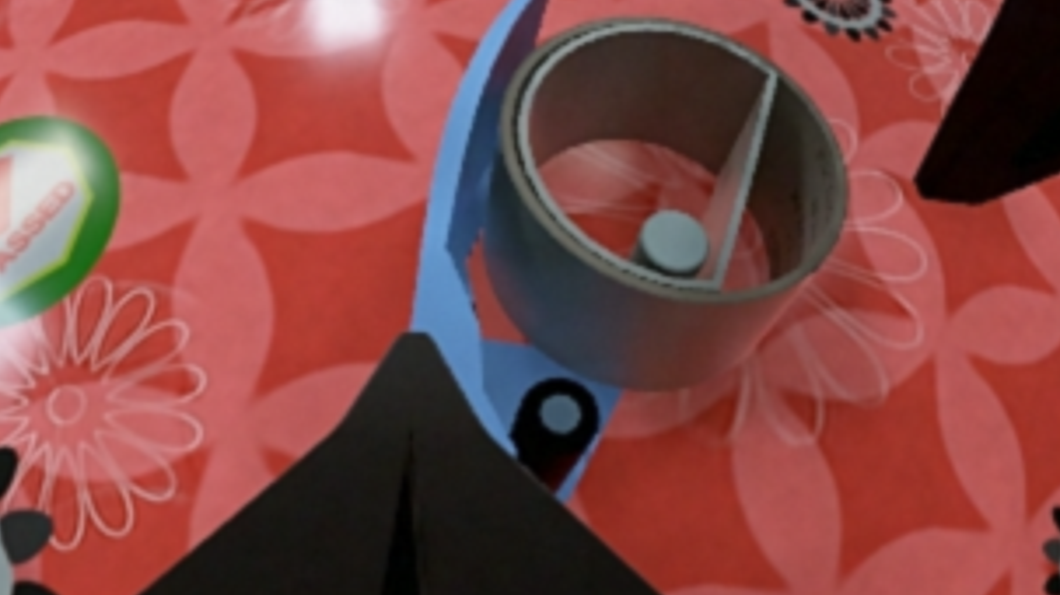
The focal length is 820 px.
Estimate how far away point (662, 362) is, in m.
0.177
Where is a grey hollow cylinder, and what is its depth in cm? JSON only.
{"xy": [655, 355], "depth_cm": 17.4}
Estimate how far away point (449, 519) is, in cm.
6.2
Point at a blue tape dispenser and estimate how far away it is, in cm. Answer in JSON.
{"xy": [662, 82], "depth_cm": 20.8}
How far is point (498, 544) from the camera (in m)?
0.059
